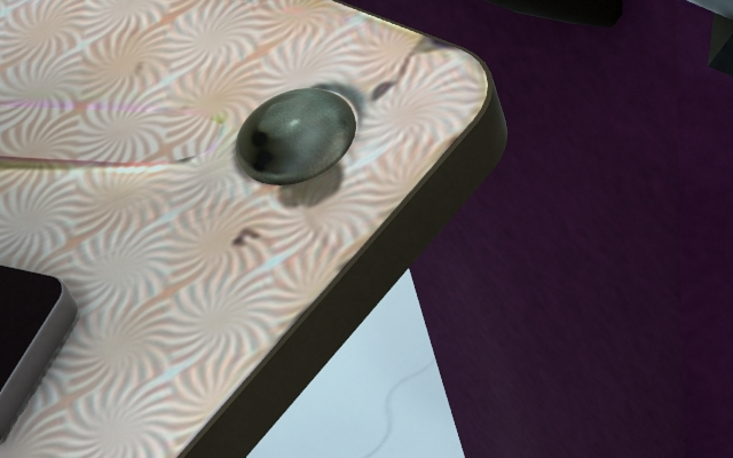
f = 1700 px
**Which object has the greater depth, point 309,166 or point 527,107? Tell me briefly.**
point 527,107

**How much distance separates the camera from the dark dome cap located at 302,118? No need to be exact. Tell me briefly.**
0.41 metres from the camera.

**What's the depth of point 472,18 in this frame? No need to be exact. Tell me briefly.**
Close to 0.66 metres.

